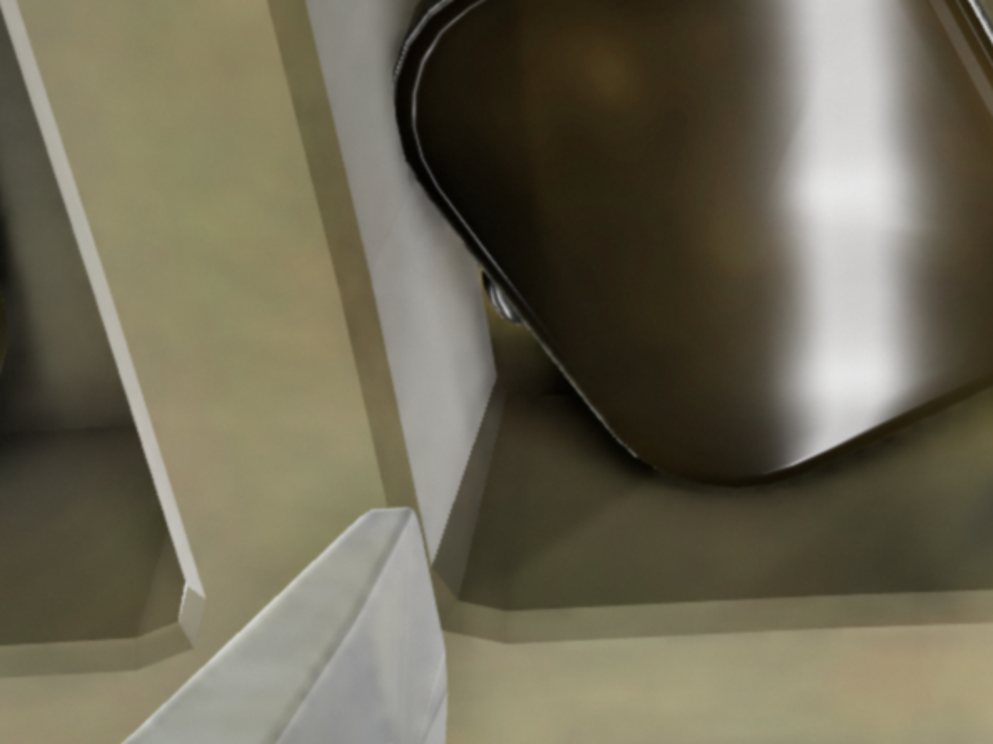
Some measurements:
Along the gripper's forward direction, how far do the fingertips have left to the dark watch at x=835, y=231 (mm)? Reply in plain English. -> Around 26 mm forward.
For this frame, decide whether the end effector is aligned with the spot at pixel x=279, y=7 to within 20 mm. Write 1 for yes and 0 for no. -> 0
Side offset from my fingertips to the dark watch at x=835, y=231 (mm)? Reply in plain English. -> 4 mm right, more or less.
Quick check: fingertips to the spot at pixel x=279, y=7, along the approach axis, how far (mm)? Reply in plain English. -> Roughly 15 mm ahead of the tips.
